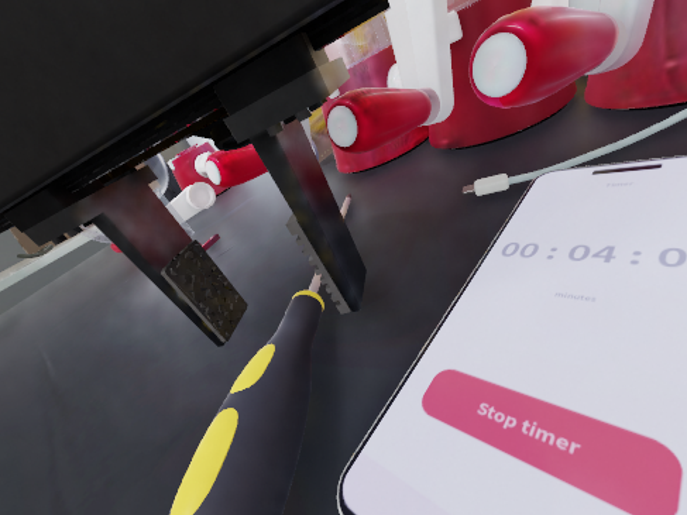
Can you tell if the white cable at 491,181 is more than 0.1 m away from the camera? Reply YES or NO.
YES
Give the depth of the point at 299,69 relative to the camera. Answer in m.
About 0.070 m
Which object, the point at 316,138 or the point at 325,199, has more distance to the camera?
The point at 316,138
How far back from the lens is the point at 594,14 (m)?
About 0.109 m
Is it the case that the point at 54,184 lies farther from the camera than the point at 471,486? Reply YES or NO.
YES
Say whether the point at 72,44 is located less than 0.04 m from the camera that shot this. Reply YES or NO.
NO
